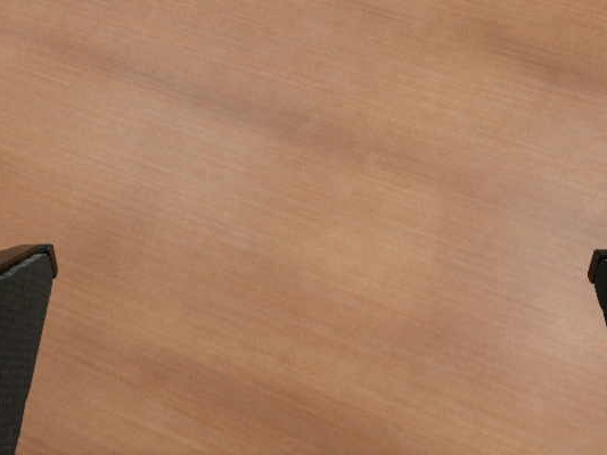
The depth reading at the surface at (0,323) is 0.085 meters.
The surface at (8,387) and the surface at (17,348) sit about 0.005 meters from each other.
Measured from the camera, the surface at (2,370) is 0.086 meters away.
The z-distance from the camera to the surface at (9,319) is 0.088 meters.
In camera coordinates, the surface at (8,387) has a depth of 0.088 meters.
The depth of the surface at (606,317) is 0.104 meters.
